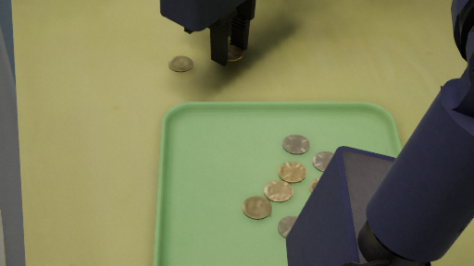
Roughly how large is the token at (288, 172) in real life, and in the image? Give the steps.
Actual size ≈ 2.4 cm
Opposite edges: (277, 172), (306, 172)
Size in pixels = 306 - 277 = 29 px
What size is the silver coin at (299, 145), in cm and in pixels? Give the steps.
Actual size ≈ 2.4 cm
Opposite edges: (282, 145), (310, 145)
Size in pixels = 310 - 282 = 28 px
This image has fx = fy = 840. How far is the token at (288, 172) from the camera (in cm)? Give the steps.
Depth = focal length × actual size / size in pixels = 840 × 2.4 / 29 = 69.5 cm
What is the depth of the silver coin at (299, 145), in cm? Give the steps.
Depth = focal length × actual size / size in pixels = 840 × 2.4 / 28 = 72.0 cm
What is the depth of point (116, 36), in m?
0.838
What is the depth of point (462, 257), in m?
0.643
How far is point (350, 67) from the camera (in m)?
0.810
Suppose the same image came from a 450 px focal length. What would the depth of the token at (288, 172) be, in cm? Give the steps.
Depth = focal length × actual size / size in pixels = 450 × 2.4 / 29 = 37.2 cm
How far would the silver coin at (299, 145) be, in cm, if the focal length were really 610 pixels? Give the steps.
Depth = focal length × actual size / size in pixels = 610 × 2.4 / 28 = 52.3 cm
